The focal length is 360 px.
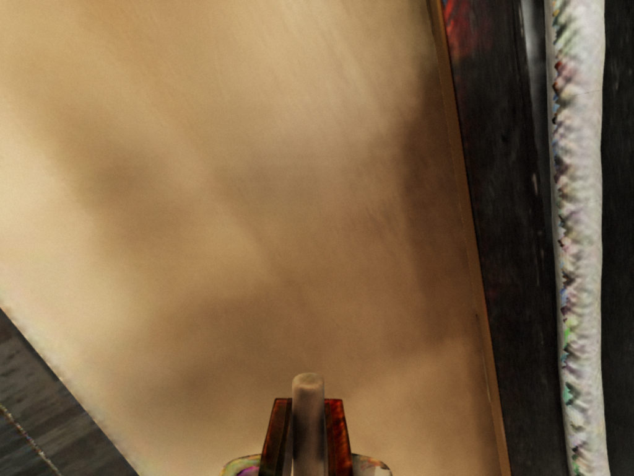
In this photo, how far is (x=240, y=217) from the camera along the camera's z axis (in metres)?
0.19

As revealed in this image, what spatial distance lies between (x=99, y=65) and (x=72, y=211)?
0.242 ft

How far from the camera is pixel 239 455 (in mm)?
223

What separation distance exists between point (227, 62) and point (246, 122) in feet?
0.09

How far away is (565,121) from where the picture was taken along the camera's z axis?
120 mm

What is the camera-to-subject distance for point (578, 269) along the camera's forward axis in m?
0.13

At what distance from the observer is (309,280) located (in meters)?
0.20

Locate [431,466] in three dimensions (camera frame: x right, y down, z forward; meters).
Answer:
(0.074, 0.147, 0.231)

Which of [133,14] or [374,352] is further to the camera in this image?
[374,352]

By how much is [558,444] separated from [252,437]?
0.16 m

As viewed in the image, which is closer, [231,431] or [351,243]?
[351,243]

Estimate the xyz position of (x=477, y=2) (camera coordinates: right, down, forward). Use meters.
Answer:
(0.053, -0.078, 0.119)

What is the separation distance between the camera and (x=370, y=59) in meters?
0.18

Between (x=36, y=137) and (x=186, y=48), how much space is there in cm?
8.6

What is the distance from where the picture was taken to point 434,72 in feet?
0.59

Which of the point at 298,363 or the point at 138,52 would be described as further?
the point at 298,363

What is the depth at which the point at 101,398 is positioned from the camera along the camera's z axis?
0.21 metres
